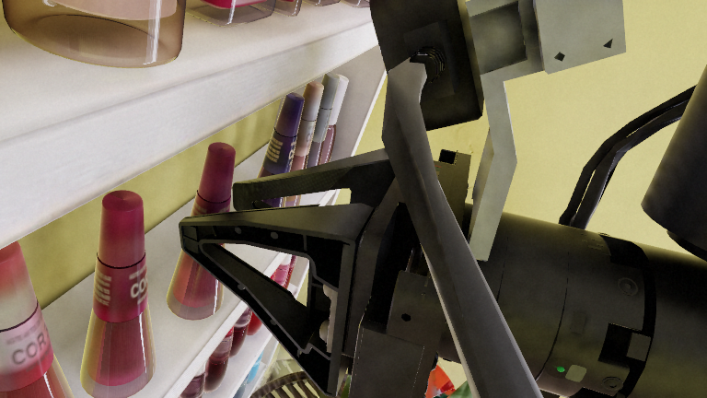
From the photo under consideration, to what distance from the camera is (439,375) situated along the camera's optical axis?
24.78 inches

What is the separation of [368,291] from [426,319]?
21mm

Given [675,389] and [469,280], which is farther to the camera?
[675,389]

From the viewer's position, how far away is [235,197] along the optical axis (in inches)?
7.27

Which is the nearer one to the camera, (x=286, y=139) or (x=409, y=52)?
(x=409, y=52)

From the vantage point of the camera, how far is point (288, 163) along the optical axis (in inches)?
9.20

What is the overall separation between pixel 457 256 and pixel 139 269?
123mm

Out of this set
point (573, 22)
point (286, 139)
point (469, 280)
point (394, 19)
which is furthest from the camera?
point (286, 139)

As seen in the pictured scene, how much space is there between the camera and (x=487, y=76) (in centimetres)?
9.6

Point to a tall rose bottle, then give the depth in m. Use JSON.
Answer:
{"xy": [123, 374], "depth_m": 0.148}

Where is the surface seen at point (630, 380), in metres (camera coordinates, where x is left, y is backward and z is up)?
(-0.080, -0.115, -0.053)

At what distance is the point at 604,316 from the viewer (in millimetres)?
111

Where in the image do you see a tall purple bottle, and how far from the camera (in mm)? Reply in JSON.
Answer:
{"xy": [287, 129], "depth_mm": 219}

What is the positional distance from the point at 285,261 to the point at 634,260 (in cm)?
25.9

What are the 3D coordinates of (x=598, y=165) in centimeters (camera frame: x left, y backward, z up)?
(-9.9, -15.9, 1.4)

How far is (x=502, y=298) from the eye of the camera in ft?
0.38

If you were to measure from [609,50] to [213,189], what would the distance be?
135 mm

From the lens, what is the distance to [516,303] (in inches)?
4.57

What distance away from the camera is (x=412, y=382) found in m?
0.10
